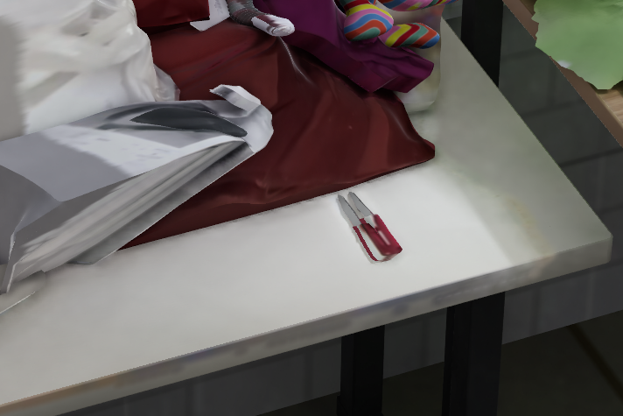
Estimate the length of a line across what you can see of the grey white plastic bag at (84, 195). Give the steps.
Actual size ≈ 13.4 cm
Edges: (48, 128), (114, 252)
Size in pixels = sqrt((114 - 48)^2 + (252 - 128)^2) = 140 px
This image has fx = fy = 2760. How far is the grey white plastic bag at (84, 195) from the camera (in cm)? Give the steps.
Distance from the camera = focal length * actual size / size in pixels = 2760 * 13.4 / 140 = 264.2 cm
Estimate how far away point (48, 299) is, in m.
2.52
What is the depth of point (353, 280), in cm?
255.9
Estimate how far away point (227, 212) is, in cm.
260.8
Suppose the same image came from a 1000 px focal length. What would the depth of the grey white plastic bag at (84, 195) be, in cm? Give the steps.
Distance from the camera = focal length * actual size / size in pixels = 1000 * 13.4 / 140 = 95.7 cm
